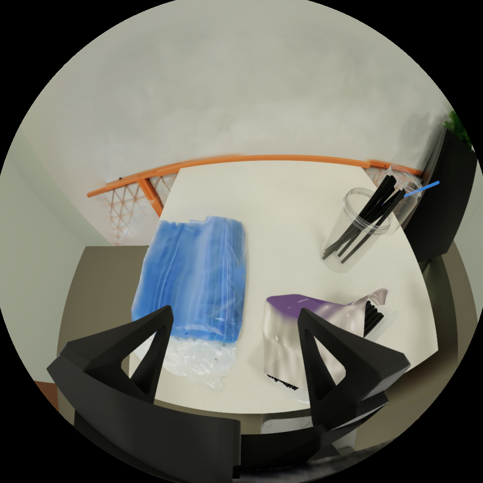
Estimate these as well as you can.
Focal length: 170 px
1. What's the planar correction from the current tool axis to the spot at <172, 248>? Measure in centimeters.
left: 17.2 cm, down: 6.9 cm
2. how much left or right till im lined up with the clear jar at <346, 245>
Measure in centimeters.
right: 19.7 cm
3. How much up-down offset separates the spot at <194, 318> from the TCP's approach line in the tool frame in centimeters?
down: 16.7 cm
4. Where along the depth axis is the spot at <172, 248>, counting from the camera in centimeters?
approximately 40.9 cm
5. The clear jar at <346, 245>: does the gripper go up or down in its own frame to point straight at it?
down
